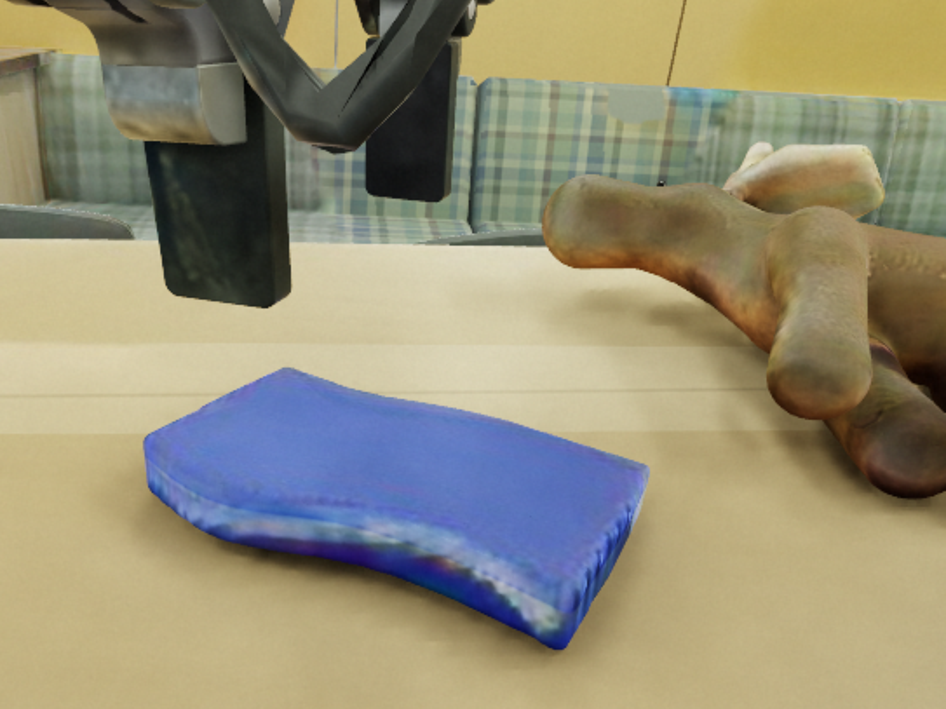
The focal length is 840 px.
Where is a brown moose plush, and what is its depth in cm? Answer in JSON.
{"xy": [849, 363], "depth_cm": 23.2}
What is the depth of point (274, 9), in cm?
11.7
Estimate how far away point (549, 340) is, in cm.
33.1
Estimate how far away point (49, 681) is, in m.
0.16
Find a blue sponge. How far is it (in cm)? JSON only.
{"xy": [473, 485], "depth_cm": 20.1}
